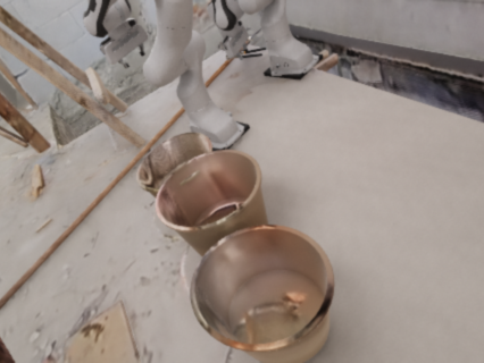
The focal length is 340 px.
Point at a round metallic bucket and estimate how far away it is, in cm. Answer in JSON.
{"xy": [224, 194], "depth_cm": 105.5}
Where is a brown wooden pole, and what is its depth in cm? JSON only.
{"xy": [157, 136], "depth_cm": 154.6}
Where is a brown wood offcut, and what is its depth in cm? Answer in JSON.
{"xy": [38, 172], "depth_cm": 173.8}
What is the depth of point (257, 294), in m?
0.79
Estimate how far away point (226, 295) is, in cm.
79.3
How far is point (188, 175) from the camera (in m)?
1.00
